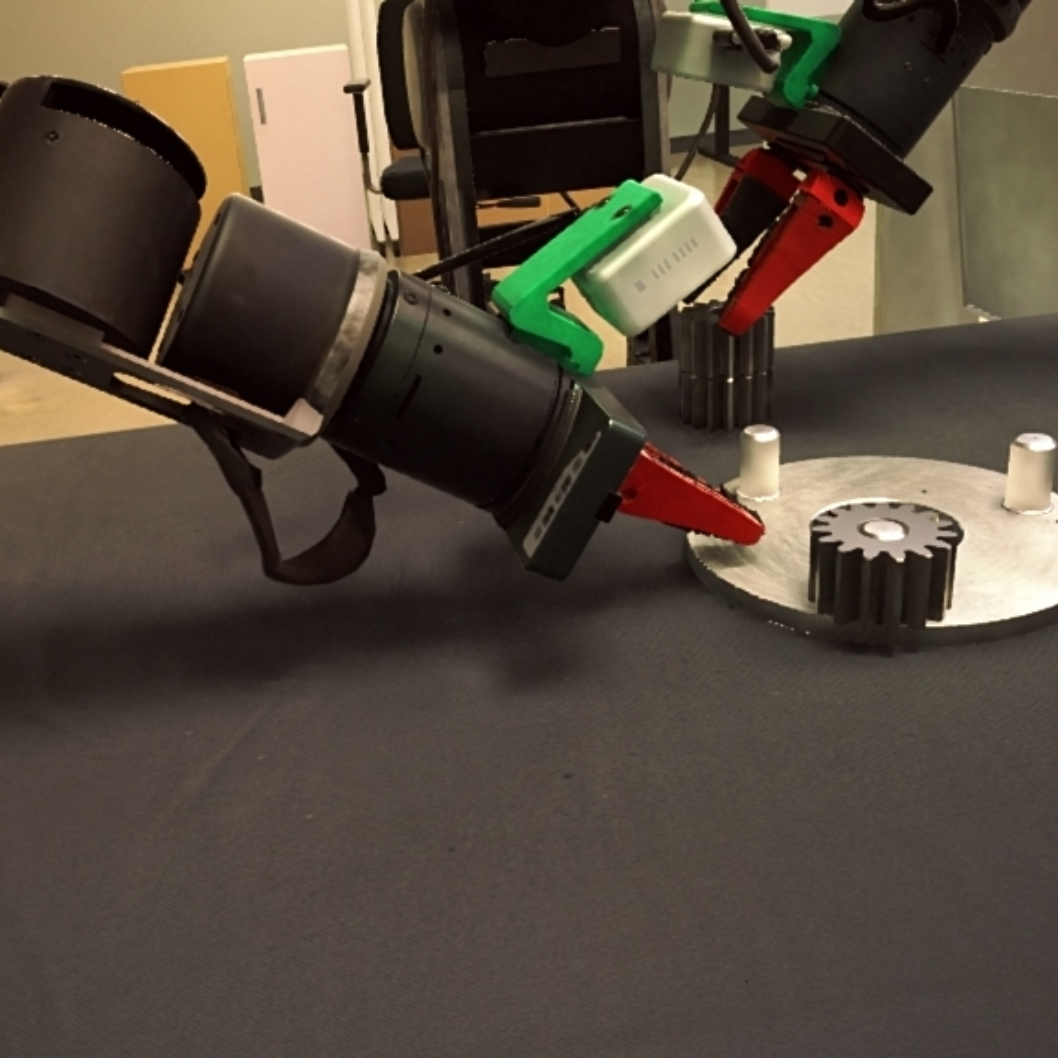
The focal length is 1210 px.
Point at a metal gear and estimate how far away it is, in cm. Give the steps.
Position in the image: (724, 410)
Edge pixels: (679, 400), (773, 399)
Span in the image = √((773 − 679)² + (400 − 399)²) = 94 px
True span ≈ 4.2 cm
Distance = focal length × true span / span in the image = 1210 × 4.2 / 94 = 54.1 cm
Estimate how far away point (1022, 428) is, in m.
0.52
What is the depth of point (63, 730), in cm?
37.8
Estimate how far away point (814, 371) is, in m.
0.61
